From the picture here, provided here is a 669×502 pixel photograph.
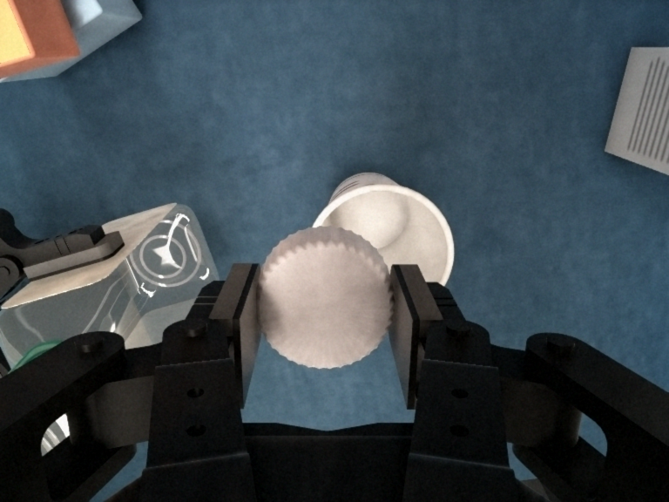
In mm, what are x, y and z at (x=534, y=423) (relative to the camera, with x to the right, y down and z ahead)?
(38, 33, 109)

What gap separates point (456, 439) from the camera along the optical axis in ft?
0.244

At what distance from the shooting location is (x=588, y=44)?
1.126 feet

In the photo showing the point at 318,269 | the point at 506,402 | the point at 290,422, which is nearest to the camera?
the point at 506,402

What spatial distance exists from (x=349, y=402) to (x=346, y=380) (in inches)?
0.74

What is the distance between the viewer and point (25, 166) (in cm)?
36.2

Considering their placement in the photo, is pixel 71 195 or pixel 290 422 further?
pixel 290 422

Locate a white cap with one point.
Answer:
(316,306)

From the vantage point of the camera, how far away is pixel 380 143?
36.1cm

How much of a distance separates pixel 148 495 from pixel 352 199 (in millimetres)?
313

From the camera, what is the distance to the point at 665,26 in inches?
13.41

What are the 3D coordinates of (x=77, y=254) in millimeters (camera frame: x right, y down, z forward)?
(-108, 2, 244)

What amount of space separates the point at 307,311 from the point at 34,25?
184mm

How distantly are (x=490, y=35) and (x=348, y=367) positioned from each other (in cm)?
23.8

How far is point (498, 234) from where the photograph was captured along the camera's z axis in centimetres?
38.2

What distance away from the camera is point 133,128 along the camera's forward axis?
0.355 metres

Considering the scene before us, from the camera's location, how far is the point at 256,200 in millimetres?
372

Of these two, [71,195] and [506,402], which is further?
[71,195]
